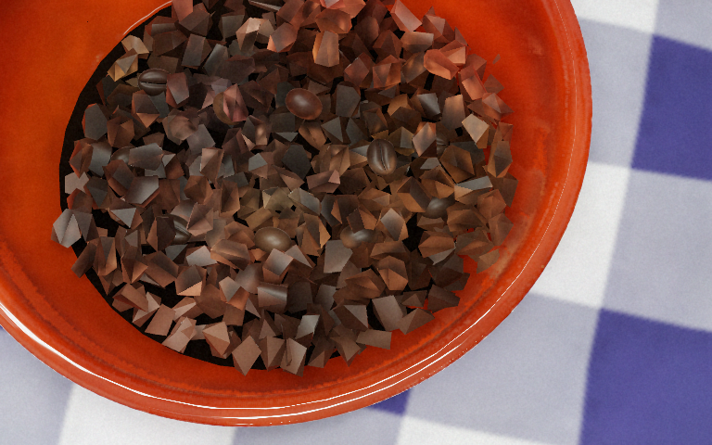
Query: How much is the distance from pixel (600, 8) to the dark brown chunks @ (322, 164)?
(a) 95 mm
(b) 326 mm
(c) 176 mm
Result: a
Query: Is the coffee bean @ (270, 241) in excess of 300 mm from the lens?
(a) No
(b) Yes
Result: b
Query: Compute the depth of pixel (263, 385) in camera coordinates.
(a) 262 mm
(b) 1049 mm
(c) 131 mm
(d) 525 mm
Result: d
